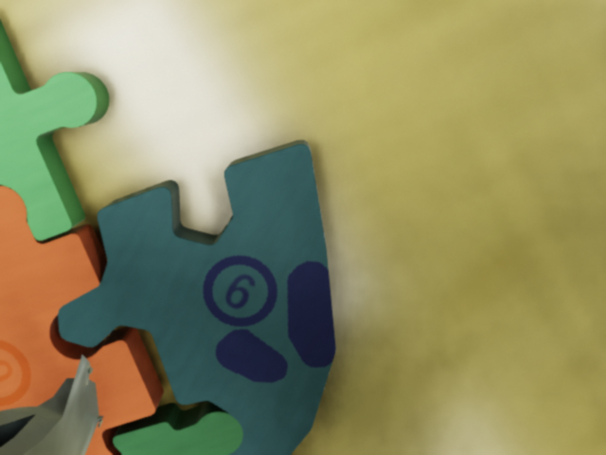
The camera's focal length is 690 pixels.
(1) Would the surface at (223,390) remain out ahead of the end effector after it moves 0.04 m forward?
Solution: no
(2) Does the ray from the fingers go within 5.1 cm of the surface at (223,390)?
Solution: yes
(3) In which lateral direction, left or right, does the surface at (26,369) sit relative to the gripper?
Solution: It's left for the surface at (26,369).
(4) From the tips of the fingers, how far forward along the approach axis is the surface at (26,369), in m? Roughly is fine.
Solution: Approximately 0.02 m.
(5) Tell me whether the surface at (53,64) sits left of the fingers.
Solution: yes
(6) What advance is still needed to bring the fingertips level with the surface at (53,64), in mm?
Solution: The surface at (53,64) is 33 mm ahead.
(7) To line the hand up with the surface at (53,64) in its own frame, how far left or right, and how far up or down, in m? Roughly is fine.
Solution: The gripper should go 0.04 m to the left and 0.02 m up.
